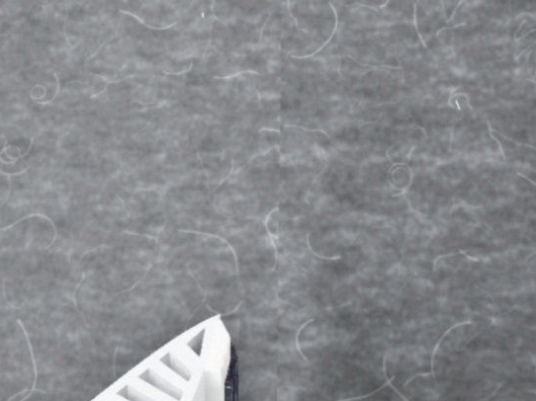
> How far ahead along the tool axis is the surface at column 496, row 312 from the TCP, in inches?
Around 0.7 in.
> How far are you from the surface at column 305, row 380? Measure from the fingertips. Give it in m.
Around 0.017 m.
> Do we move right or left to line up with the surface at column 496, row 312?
Right.
